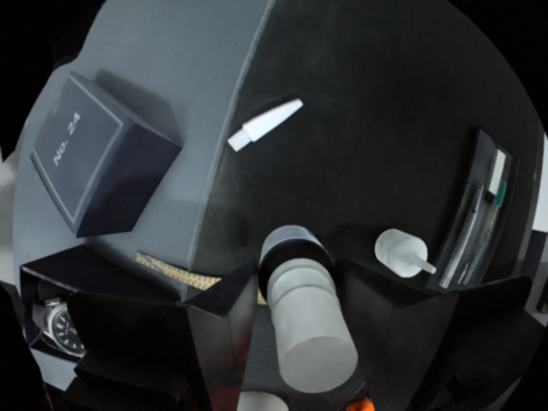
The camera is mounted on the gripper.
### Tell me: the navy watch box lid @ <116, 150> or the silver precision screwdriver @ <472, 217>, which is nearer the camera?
The navy watch box lid

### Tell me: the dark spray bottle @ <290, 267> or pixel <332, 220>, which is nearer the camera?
The dark spray bottle @ <290, 267>

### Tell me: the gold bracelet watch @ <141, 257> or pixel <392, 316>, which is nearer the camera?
Pixel <392, 316>

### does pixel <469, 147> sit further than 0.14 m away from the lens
Yes

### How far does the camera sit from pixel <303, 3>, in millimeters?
175 mm

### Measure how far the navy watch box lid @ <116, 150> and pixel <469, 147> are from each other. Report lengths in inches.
10.8 in

